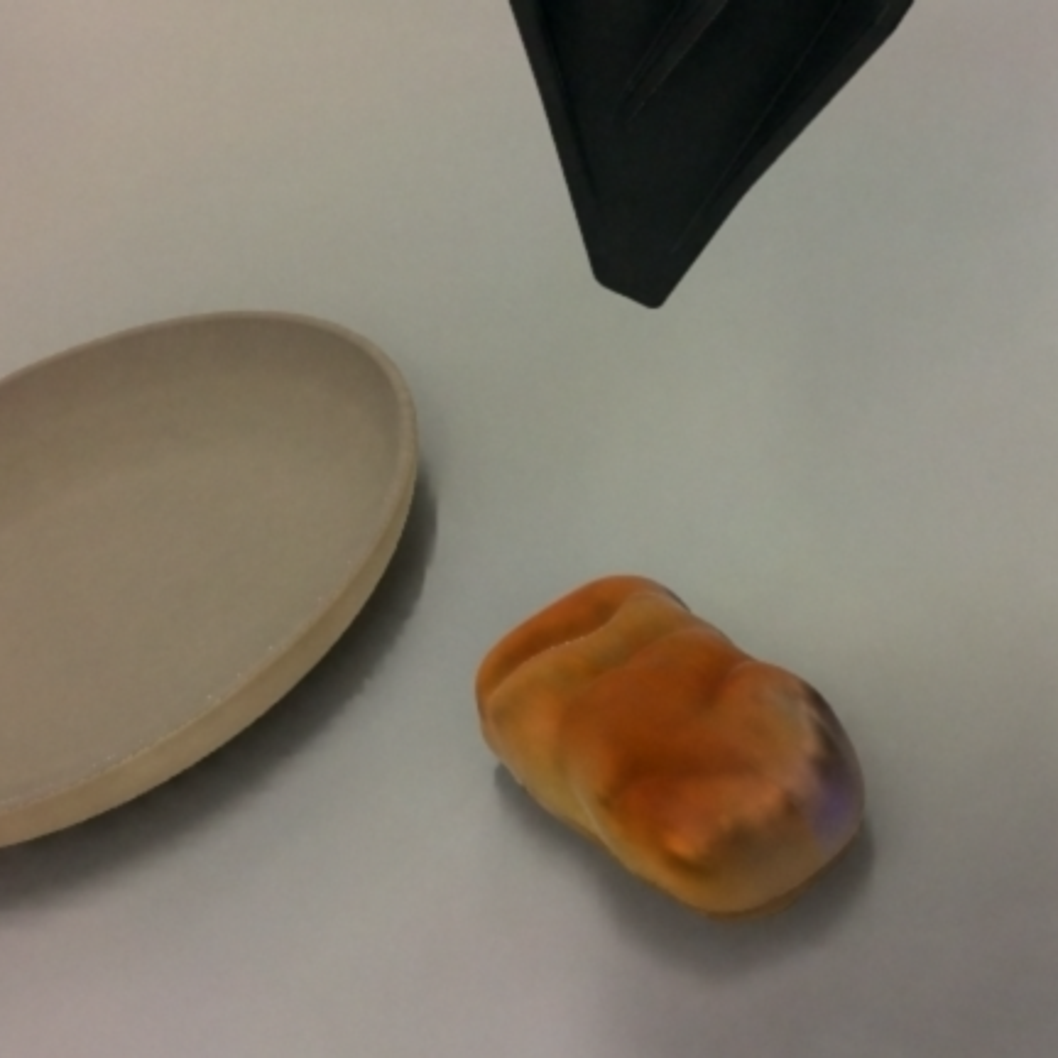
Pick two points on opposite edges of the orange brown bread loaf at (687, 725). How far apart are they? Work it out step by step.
Actual span ≈ 5.5 cm
Edge pixels: (599, 847), (741, 651)
Span in pixels = √((741 − 599)² + (847 − 651)²) = 242 px
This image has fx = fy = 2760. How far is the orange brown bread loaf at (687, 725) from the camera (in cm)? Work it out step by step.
Depth = focal length × actual span ÷ span in pixels = 2760 × 5.5 ÷ 242 = 62.7 cm
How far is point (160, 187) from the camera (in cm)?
101.4
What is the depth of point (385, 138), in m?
0.98
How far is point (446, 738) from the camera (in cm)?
70.4
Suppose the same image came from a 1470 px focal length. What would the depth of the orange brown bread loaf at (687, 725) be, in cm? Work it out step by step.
Depth = focal length × actual span ÷ span in pixels = 1470 × 5.5 ÷ 242 = 33.4 cm
